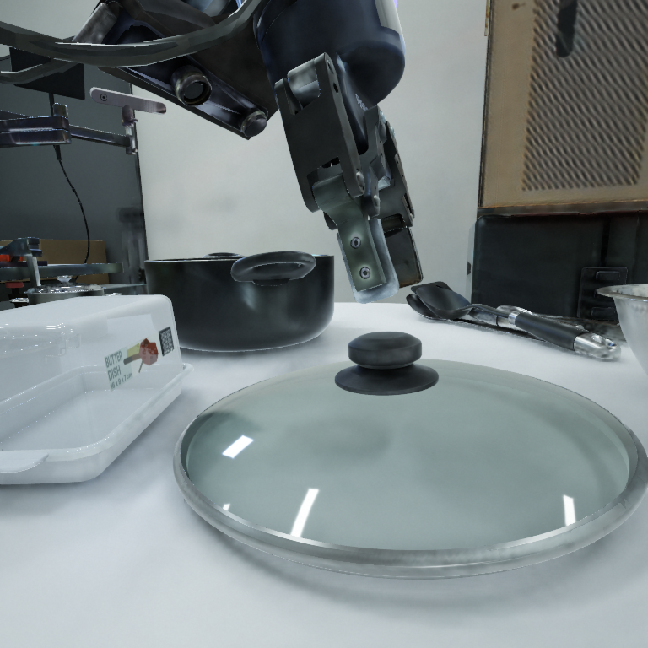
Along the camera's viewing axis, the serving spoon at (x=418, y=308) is 66cm out.
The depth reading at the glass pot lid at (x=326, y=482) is 15cm.
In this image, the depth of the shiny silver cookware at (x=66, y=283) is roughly 54cm.
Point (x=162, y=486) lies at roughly 19cm from the camera.
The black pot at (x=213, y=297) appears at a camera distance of 42cm.
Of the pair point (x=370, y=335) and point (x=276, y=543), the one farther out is point (x=370, y=335).
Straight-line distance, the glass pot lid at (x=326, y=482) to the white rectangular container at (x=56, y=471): 14cm.
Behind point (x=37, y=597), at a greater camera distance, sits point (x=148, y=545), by 2cm.
